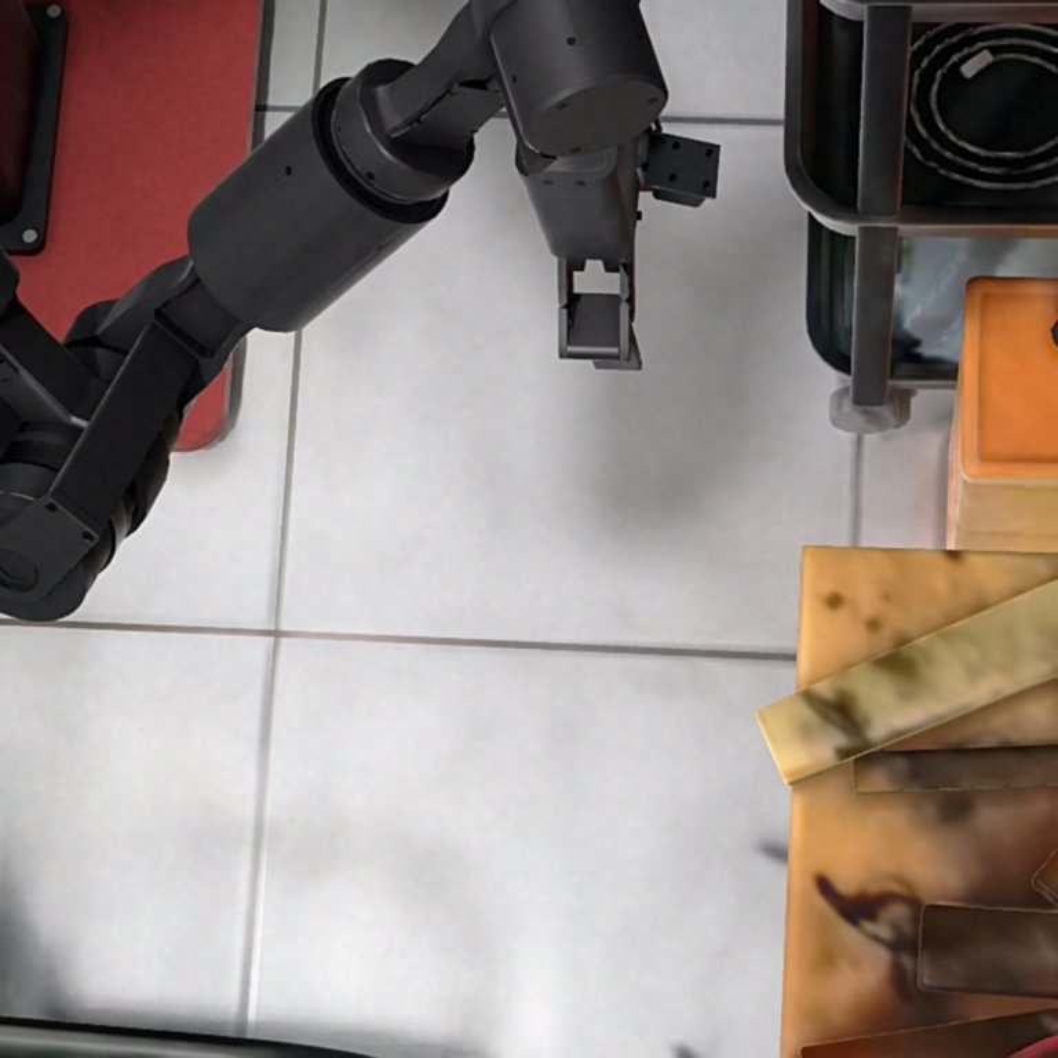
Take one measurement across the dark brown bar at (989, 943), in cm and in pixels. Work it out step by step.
Real span ≈ 3.6 cm
Edges: (986, 995), (992, 908)
Span in the image = √((992 − 986)² + (995 − 908)²) = 87 px
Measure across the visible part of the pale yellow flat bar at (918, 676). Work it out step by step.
Real span ≈ 3.7 cm
Edges: (905, 646), (939, 725)
Span in the image = √((939 − 905)² + (725 − 646)²) = 86 px
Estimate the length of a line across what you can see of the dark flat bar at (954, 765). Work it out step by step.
Real span ≈ 1.8 cm
Edges: (954, 748), (956, 790)
Span in the image = √((956 − 954)² + (790 − 748)²) = 42 px
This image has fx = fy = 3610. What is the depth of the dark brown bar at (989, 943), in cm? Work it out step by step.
Depth = focal length × real span / span in the image = 3610 × 3.6 / 87 = 149.4 cm
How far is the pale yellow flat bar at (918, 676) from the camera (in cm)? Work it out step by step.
Depth = focal length × real span / span in the image = 3610 × 3.7 / 86 = 155.3 cm
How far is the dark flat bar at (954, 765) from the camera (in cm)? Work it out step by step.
Depth = focal length × real span / span in the image = 3610 × 1.8 / 42 = 154.7 cm
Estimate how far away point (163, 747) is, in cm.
249.3
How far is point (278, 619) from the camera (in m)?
2.517
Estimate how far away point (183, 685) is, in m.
2.506
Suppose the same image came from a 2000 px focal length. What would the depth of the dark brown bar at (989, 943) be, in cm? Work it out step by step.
Depth = focal length × real span / span in the image = 2000 × 3.6 / 87 = 82.8 cm
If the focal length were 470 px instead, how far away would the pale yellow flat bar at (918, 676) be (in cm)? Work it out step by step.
Depth = focal length × real span / span in the image = 470 × 3.7 / 86 = 20.2 cm
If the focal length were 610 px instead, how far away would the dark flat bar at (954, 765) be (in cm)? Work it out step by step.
Depth = focal length × real span / span in the image = 610 × 1.8 / 42 = 26.1 cm
